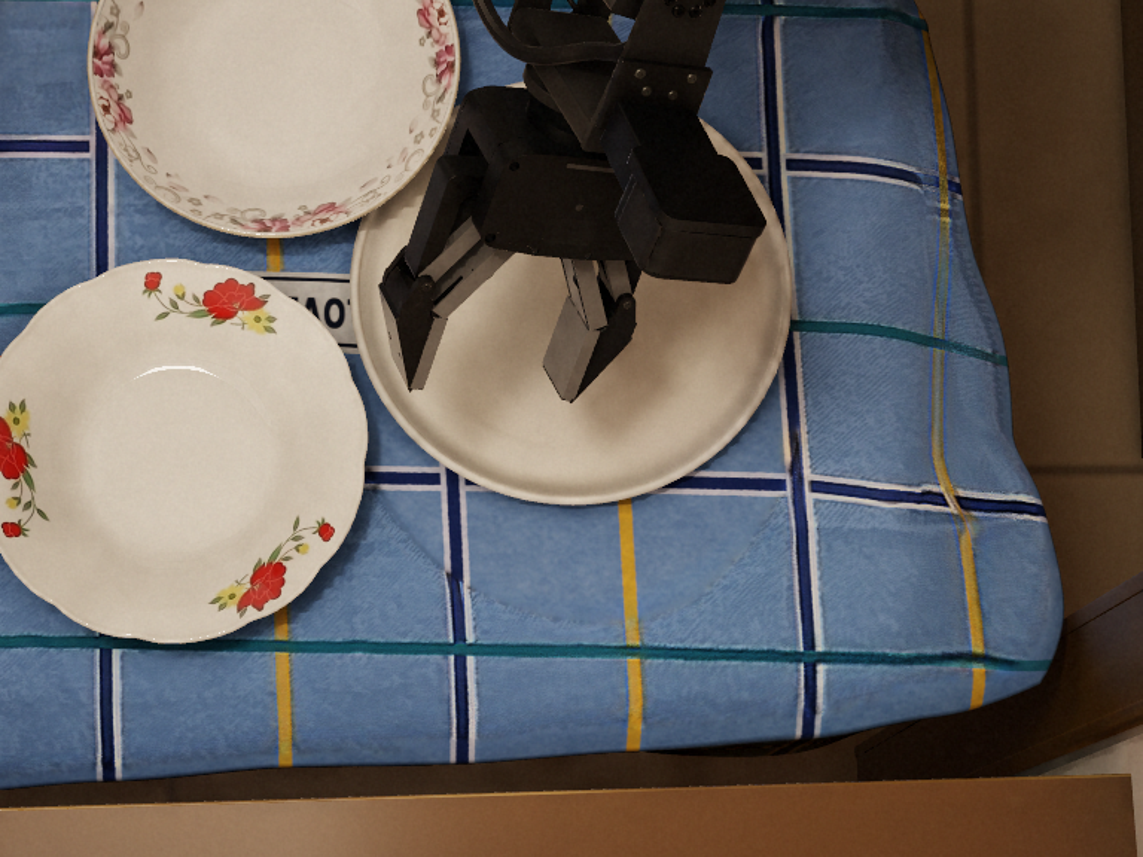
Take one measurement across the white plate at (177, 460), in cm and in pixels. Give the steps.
True span ≈ 18.0 cm
Edges: (183, 258), (183, 642)
Span in the image = 642 - 258 = 384 px
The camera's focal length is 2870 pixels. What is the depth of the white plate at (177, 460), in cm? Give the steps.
Distance from the camera = focal length × true span / span in the image = 2870 × 18.0 / 384 = 134.5 cm
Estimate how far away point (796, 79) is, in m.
1.39
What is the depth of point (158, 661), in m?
1.32
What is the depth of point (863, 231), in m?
1.38
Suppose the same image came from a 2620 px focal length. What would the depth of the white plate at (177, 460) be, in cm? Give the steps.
Distance from the camera = focal length × true span / span in the image = 2620 × 18.0 / 384 = 122.8 cm
